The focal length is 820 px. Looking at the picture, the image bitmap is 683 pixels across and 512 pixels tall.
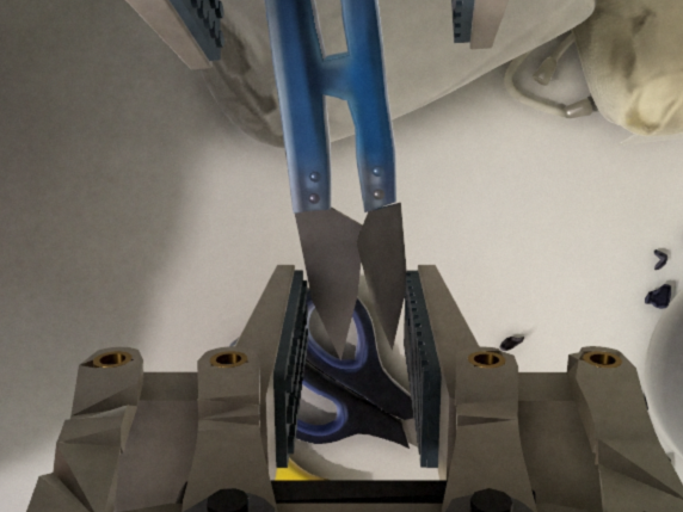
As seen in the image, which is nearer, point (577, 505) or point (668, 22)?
point (577, 505)

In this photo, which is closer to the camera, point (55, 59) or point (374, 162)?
point (374, 162)

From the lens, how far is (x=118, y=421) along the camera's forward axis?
112mm

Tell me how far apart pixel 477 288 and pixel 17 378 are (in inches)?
9.20

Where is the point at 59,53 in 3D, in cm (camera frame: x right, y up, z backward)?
(-13.3, 9.6, -38.9)

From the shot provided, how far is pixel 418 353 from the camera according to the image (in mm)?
151

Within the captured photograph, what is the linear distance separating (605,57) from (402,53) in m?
0.12

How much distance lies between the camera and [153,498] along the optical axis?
0.437ft

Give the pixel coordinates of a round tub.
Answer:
[681, 401]

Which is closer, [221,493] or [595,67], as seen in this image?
[221,493]

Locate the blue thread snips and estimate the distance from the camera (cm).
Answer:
[305,73], 17.1 cm

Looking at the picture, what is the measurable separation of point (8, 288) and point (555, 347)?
278 millimetres

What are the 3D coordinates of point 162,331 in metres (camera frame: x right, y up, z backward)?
(-0.089, -0.037, -0.410)

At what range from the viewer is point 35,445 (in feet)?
1.34

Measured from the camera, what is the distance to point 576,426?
0.13 meters

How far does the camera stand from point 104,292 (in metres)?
0.41

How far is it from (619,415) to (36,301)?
1.125 feet

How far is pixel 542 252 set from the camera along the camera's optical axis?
429 millimetres

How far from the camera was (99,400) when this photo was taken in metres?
0.12
